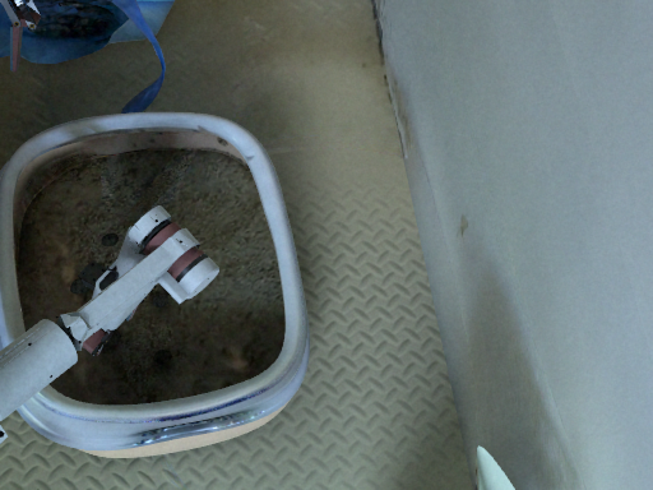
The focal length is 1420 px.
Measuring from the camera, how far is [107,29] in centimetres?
207.2

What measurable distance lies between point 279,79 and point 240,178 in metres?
0.22

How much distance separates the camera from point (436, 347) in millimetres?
1868

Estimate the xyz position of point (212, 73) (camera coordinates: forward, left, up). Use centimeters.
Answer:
(206.1, 16.5, 24.8)

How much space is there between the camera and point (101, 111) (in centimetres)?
200.6

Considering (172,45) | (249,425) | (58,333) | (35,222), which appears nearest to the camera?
(58,333)

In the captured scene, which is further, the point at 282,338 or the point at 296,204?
the point at 296,204

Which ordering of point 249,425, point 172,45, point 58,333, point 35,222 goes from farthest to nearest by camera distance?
1. point 172,45
2. point 35,222
3. point 249,425
4. point 58,333

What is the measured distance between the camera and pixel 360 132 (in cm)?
203.5

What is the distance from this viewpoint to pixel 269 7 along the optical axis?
2.14 meters

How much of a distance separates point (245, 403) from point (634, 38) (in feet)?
2.26

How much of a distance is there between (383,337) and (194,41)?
21.44 inches

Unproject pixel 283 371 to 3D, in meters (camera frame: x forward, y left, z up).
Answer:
(1.681, 0.050, -0.150)

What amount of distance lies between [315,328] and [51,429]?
385 millimetres

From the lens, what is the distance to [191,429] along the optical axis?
167.3 cm

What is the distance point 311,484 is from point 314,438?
6.1 cm

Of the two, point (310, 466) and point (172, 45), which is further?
point (172, 45)

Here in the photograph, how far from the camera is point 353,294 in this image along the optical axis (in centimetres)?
189.6

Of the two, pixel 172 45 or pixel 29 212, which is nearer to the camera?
pixel 29 212

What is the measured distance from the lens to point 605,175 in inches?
50.50

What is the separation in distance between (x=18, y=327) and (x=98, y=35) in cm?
55.5

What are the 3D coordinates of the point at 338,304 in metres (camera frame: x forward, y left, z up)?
(1.886, -0.016, -0.079)

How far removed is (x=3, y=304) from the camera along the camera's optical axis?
1696 millimetres
